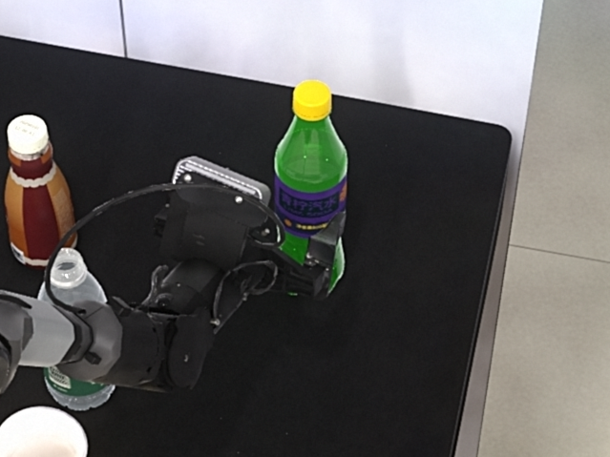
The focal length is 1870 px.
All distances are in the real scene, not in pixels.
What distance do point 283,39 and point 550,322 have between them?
93.0 centimetres

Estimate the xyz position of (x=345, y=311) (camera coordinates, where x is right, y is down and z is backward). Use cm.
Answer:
(3.6, 7.4, -167.9)

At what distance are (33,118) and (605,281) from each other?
1.253 metres

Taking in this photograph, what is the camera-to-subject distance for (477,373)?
2.150m

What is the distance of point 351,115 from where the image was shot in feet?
6.010

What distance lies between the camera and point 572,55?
2.944 m

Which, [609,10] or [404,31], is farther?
[609,10]

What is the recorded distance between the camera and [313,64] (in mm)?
1829

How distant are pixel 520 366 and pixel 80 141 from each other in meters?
0.952

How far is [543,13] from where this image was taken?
300.4cm

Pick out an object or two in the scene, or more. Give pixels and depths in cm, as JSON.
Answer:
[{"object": "brown coffee bottle", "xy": [46, 190], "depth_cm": 163.2}]

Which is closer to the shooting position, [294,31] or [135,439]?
[135,439]

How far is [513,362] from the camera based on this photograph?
2.566 m

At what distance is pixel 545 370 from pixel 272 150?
879 mm

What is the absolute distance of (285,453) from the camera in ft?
5.192

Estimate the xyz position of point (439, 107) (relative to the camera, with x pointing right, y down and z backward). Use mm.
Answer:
(132, -119, -1833)

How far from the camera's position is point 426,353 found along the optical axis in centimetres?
165.0

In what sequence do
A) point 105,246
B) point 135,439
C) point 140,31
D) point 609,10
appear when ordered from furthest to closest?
point 609,10 → point 140,31 → point 105,246 → point 135,439
